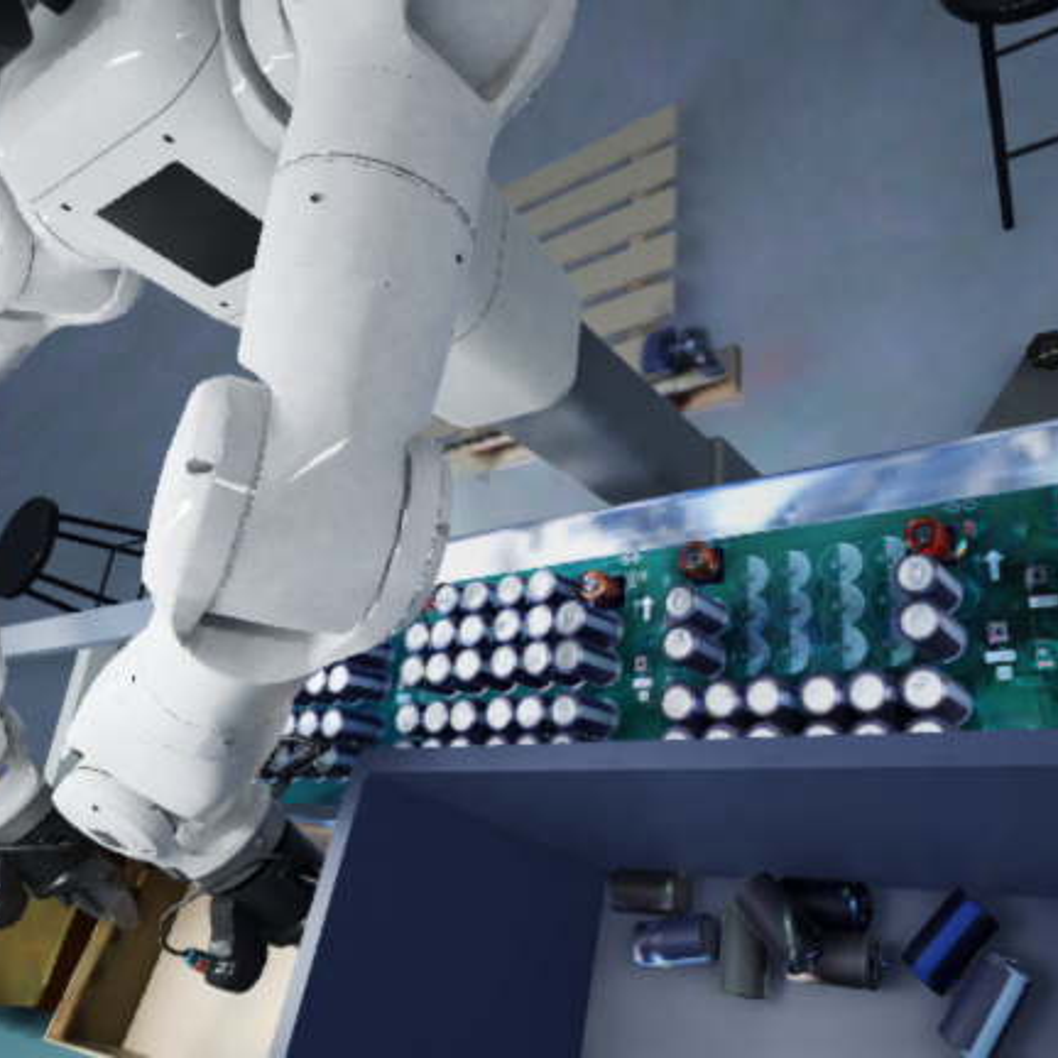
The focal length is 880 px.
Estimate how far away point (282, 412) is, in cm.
34.9
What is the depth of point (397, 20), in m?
0.385
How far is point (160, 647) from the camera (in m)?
0.411
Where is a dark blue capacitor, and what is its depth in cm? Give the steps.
Position in the image: (951, 922)
Edges: (914, 984), (979, 904)
Size in pixels = sqrt((979 - 914)^2 + (984 - 904)^2) = 103 px
Real size ≈ 6.9 cm
Depth = focal length * real size / size in pixels = 880 * 6.9 / 103 = 59.0 cm
